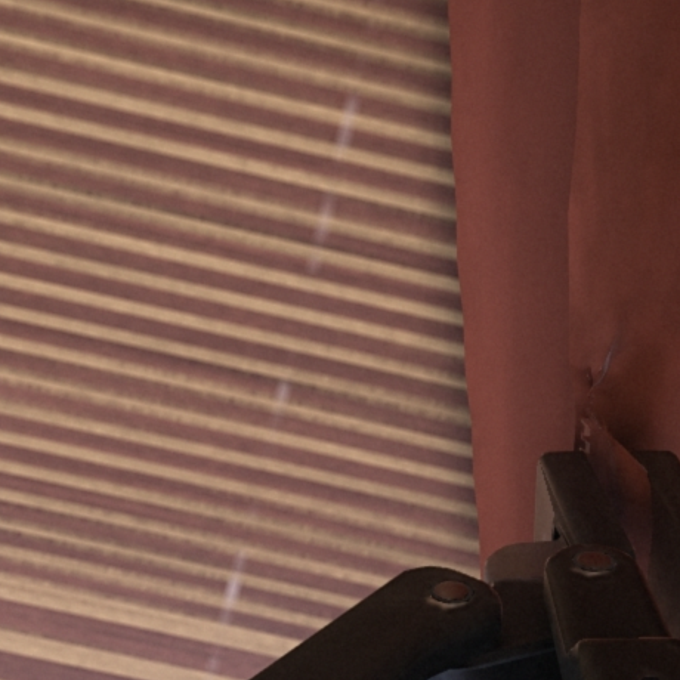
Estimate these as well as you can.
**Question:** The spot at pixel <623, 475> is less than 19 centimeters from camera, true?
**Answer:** yes

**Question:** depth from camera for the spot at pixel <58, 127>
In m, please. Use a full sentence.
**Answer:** The camera is separated from the spot at pixel <58, 127> by 0.228 meters.

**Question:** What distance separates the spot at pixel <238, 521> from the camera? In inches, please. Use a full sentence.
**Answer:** The camera sees the spot at pixel <238, 521> at a depth of 9.7 inches.

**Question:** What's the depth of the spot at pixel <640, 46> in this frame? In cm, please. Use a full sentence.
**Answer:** Seen from the camera, the spot at pixel <640, 46> lies at a depth of 13.3 centimeters.

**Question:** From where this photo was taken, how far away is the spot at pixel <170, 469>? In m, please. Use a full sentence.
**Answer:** The spot at pixel <170, 469> sits 0.245 meters from the camera.

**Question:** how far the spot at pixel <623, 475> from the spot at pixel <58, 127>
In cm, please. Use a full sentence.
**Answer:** The estimated distance from the spot at pixel <58, 127> to the spot at pixel <623, 475> is 14.5 centimeters.

